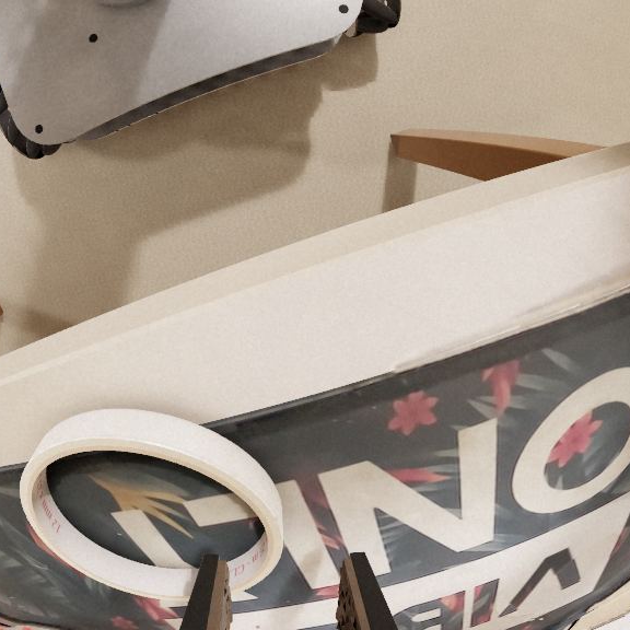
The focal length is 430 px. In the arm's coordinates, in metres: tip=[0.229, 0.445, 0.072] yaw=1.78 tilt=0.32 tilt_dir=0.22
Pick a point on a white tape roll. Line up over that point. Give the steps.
White tape roll: at (138, 578)
Going straight down, the gripper lands at: (282, 516)
Offset right in the image ≈ -0.053 m
Offset up in the image ≈ -0.034 m
Image right, in the arm's axes = (cos(yaw), sin(yaw)) = (cos(1.78), sin(1.78)) = (-0.208, 0.978)
Image up, in the arm's axes = (-sin(yaw), cos(yaw)) = (-0.978, -0.208)
Move = offset right × image right + offset up × image up = -0.053 × (-0.208, 0.978) + (-0.034) × (-0.978, -0.208) = (0.044, -0.045) m
Target = tip + move = (0.229, 0.445) + (0.044, -0.045) = (0.273, 0.400) m
Distance to move = √(0.044² + (-0.045)²) = 0.063 m
Lined up before moving (within 0.02 m)? 0.063 ≥ 0.02, so no
